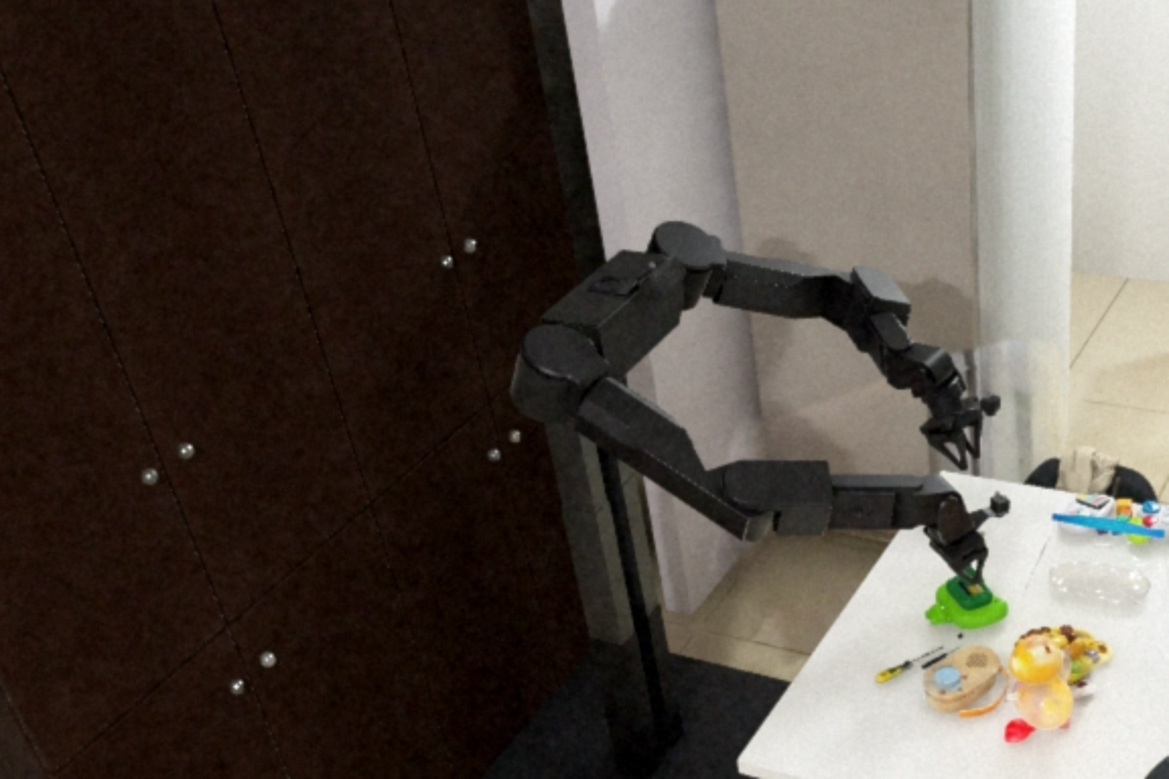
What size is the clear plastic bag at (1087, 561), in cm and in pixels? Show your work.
Physical size: about 21.6 cm
Endpoints: (1039, 554), (1168, 573)
Size in pixels = sqrt((1168 - 1039)^2 + (573 - 554)^2) = 130 px
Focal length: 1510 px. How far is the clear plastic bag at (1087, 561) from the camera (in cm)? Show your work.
Distance from the camera = focal length * physical size / size in pixels = 1510 * 21.6 / 130 = 250.9 cm
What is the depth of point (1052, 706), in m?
2.211
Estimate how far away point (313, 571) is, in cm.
279.7
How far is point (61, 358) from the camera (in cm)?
222.1
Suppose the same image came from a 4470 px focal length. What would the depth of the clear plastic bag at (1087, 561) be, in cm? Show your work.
Distance from the camera = focal length * physical size / size in pixels = 4470 * 21.6 / 130 = 742.7 cm
